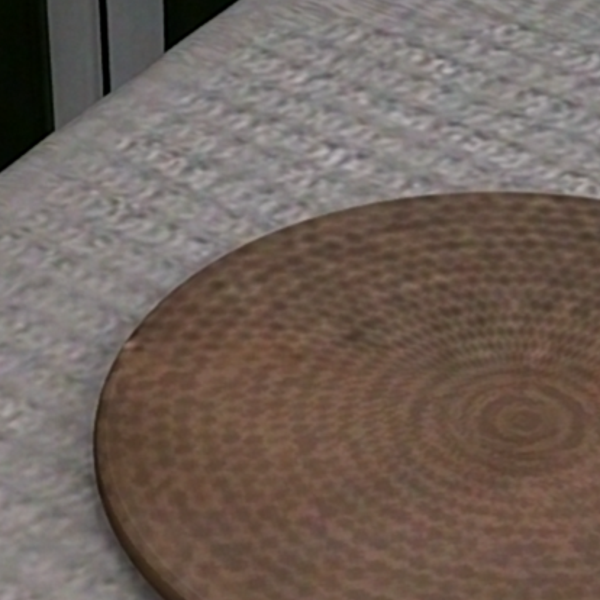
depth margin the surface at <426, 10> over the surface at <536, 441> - 14.7 centimeters
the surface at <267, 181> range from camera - 67.4 centimeters
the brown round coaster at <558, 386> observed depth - 60.2 centimeters
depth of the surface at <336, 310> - 62.3 centimeters
